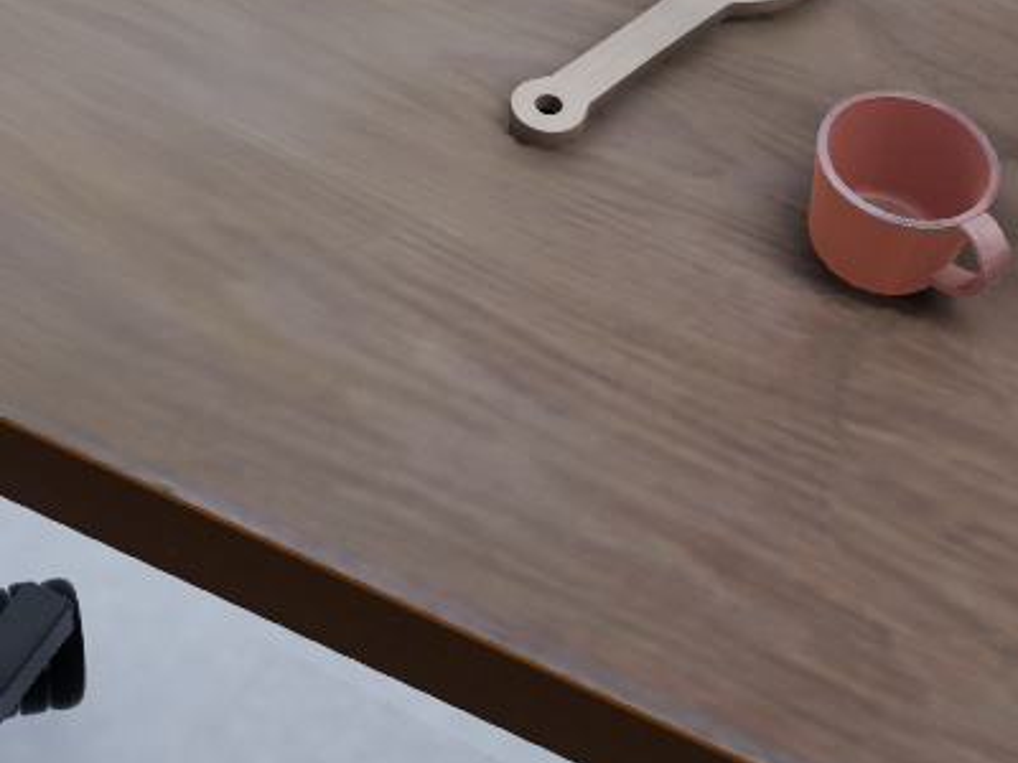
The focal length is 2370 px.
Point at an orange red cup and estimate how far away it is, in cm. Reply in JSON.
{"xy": [914, 214], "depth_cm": 78.7}
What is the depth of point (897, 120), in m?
0.773
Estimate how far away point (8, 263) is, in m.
0.694
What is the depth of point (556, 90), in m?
0.783
